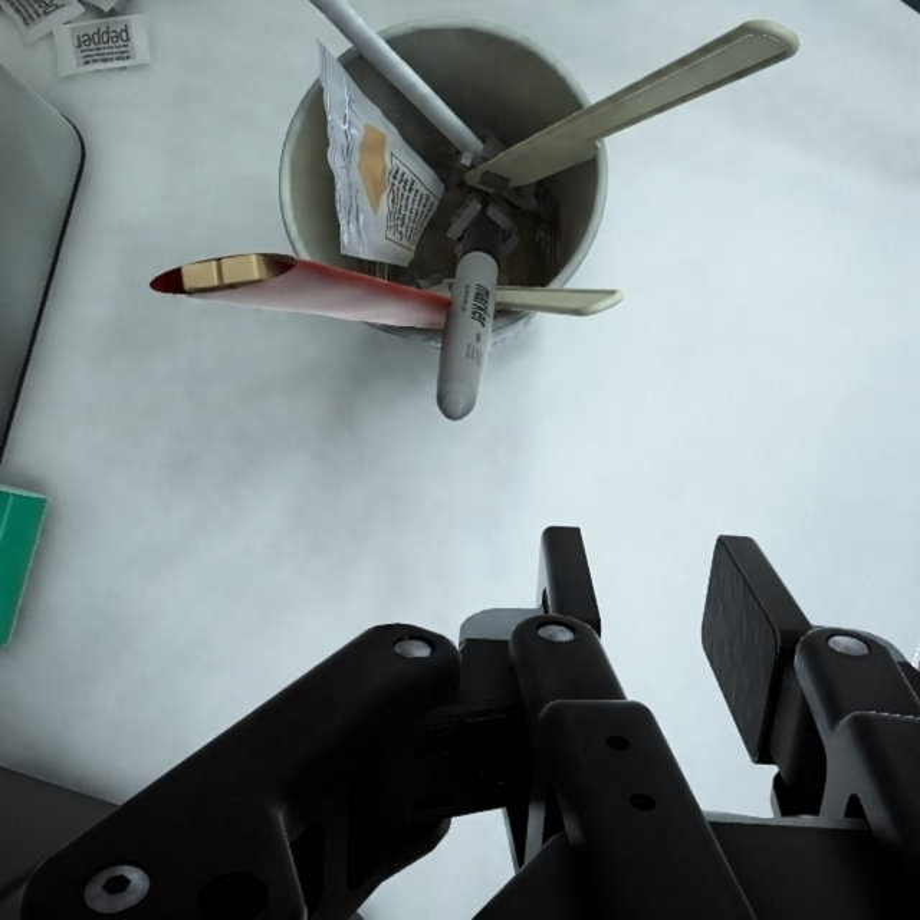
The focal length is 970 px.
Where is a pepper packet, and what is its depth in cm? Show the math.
Position in the image: (108, 43)
Edges: (56, 51), (147, 37)
Apparent span = √((147 − 56)² + (51 − 37)²) = 92 px
Physical span ≈ 3.9 cm
Distance = focal length × physical span / apparent span = 970 × 3.9 / 92 = 41.1 cm
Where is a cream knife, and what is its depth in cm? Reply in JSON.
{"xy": [649, 94], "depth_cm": 21.1}
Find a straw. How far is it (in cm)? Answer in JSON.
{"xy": [459, 135], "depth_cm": 29.2}
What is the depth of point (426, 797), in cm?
12.0
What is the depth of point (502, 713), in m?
0.12
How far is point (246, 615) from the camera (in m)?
0.38
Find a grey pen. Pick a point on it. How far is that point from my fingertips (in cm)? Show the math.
Where the fingertips would meet: at (636, 581), depth ≈ 17.1 cm
Grey pen: at (470, 352), depth ≈ 21.4 cm
Ahead = object depth − fingertip depth = 21.4 − 17.1 = 4.3 cm
Right of the fingertips ≈ -2.9 cm
Down from the fingertips ≈ -4.5 cm
Distance = √(ahead² + right² + down²) = √(4.3² + (-2.9)² + (-4.5)²) = 6.9 cm
